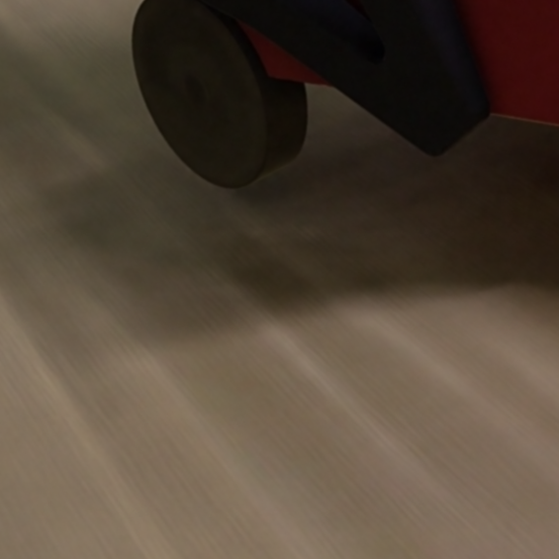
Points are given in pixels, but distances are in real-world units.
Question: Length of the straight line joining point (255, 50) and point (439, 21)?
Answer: 5.0 centimeters.

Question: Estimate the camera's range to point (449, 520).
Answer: 26.5 centimeters.

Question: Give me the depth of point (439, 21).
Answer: 30.1 centimeters.

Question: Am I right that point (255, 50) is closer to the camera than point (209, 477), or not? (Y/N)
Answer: N.

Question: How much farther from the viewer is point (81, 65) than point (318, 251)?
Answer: 11.0 centimeters.

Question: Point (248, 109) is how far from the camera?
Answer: 34.9 centimeters.

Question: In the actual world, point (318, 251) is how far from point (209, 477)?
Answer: 6.6 centimeters.

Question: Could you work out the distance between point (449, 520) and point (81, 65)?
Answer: 21.1 centimeters.

